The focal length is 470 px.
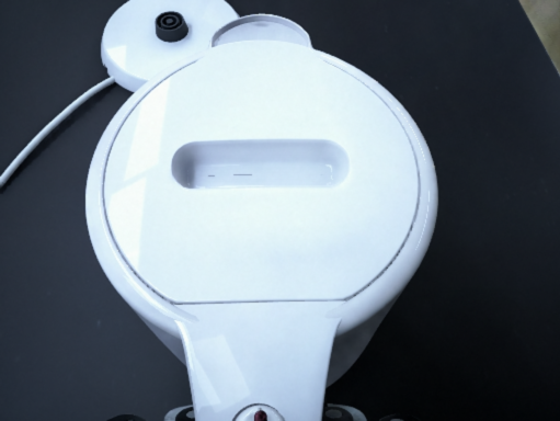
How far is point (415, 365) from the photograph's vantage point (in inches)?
11.99

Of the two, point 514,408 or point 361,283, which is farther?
point 514,408

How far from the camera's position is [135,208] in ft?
0.505

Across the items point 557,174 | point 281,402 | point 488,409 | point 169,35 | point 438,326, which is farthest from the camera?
point 169,35

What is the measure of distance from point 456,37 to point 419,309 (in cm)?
27.3

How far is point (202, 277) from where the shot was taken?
14.4 centimetres

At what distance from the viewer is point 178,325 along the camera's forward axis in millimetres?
139

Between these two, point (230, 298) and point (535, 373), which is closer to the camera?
point (230, 298)

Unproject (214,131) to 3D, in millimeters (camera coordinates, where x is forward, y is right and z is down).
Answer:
(165, -23, -28)

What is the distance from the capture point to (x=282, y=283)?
0.143 metres

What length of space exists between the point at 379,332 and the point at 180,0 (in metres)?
0.355

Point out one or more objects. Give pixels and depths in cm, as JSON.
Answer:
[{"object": "power cord", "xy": [71, 109], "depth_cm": 39.7}, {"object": "white kettle", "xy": [304, 216], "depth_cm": 15.1}]

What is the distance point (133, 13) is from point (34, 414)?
1.139ft

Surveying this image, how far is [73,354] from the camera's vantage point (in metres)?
0.310

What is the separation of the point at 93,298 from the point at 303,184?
22.4 centimetres

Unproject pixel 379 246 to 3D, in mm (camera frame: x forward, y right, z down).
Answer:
(149, 32, 11)

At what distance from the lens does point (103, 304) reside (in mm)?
326

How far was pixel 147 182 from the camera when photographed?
0.158 meters
